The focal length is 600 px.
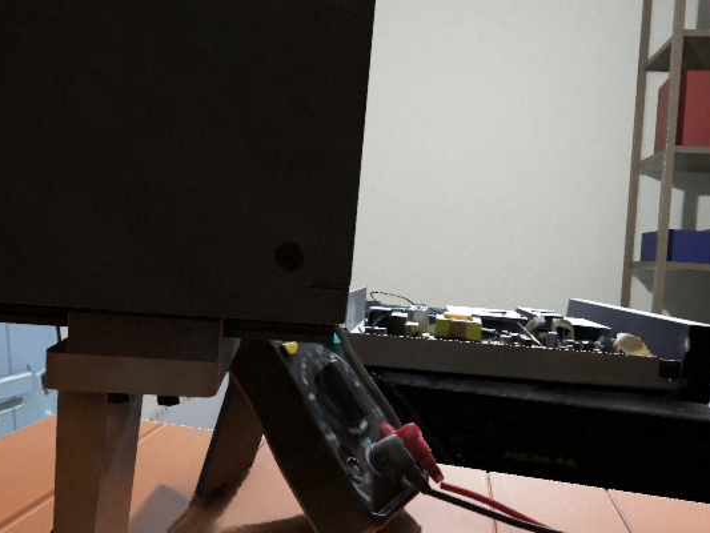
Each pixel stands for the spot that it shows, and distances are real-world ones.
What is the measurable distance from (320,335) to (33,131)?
0.176 ft

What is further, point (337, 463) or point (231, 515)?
point (231, 515)

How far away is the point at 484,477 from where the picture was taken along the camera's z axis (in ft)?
0.95

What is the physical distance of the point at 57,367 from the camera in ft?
0.31

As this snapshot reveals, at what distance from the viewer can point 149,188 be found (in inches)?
3.54

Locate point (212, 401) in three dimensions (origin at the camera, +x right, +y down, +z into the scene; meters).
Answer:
(-0.304, 0.288, 1.277)

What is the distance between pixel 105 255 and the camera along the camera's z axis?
0.297 ft

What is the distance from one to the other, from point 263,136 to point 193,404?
1.17 m

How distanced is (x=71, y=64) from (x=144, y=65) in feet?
0.03

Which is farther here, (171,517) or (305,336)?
(171,517)

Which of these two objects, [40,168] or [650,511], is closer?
[40,168]

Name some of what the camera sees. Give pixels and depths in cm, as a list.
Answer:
- black multimeter (321, 439): 20.9 cm
- open amplifier chassis (686, 353): 47.6 cm

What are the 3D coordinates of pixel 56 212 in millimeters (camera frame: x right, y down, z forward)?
(-44, -8, 89)

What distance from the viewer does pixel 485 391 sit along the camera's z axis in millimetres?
499

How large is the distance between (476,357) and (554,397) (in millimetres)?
73

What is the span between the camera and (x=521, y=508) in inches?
10.25

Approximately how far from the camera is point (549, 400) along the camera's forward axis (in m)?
0.48

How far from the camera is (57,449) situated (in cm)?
10.3
